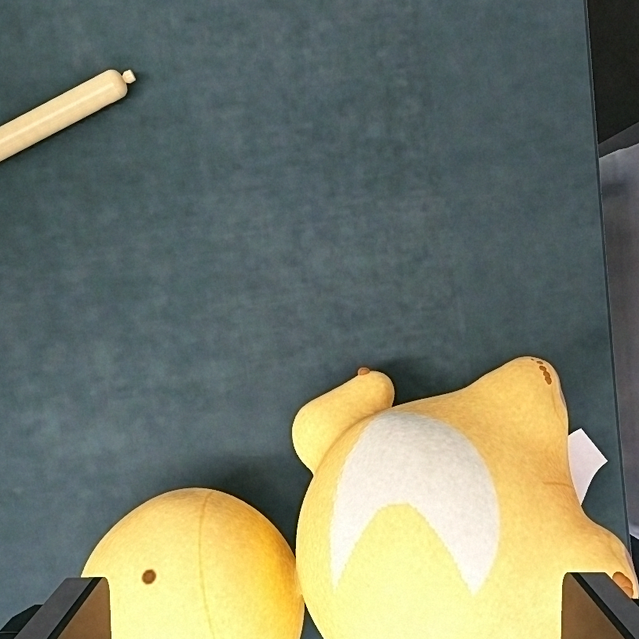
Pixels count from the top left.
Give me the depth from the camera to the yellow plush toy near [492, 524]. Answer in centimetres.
approx. 23.4 centimetres

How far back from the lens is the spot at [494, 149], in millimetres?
approx. 335 millimetres

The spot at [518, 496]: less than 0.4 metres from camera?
yes

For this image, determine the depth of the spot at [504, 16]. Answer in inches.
approx. 13.1 inches

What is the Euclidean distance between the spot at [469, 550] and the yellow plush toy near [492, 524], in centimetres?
approx. 1.2 centimetres

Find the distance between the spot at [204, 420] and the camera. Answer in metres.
approx. 0.342 metres

